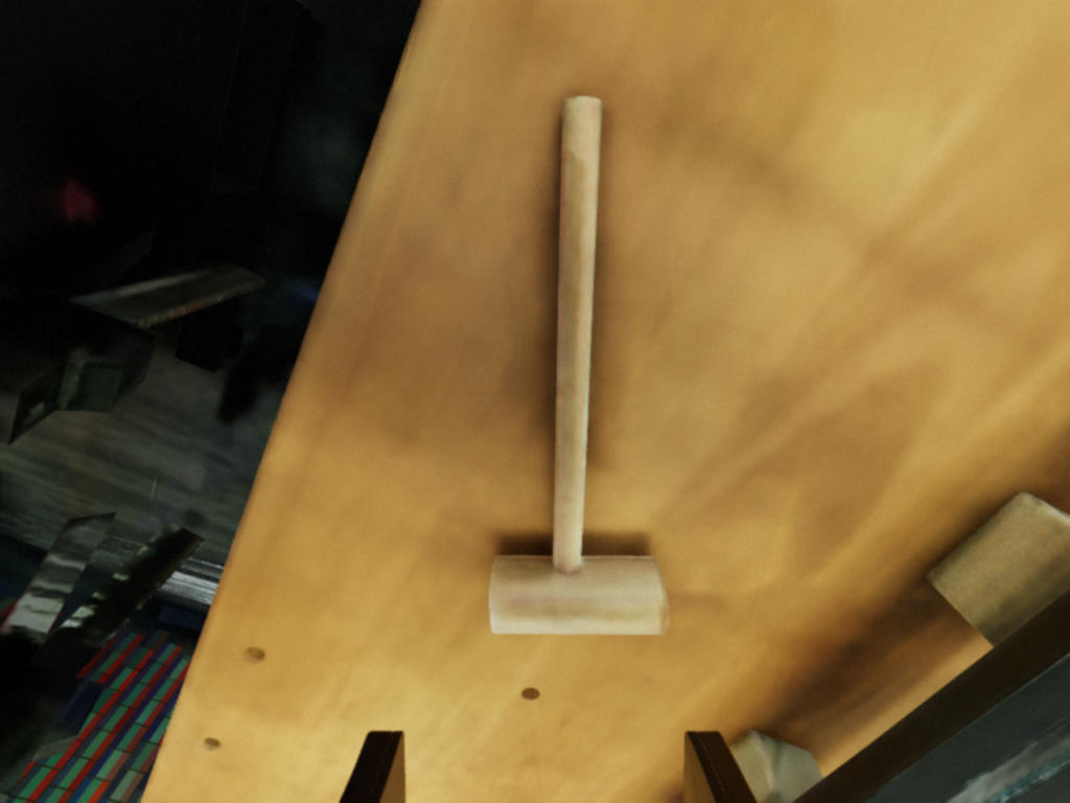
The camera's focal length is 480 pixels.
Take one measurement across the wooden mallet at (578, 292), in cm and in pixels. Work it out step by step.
Real size ~ 16.7 cm
Edges: (578, 96), (578, 633)
Size in the image = 633 - 96 = 537 px
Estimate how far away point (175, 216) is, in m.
0.303
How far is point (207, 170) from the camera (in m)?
0.313
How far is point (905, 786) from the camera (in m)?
0.170
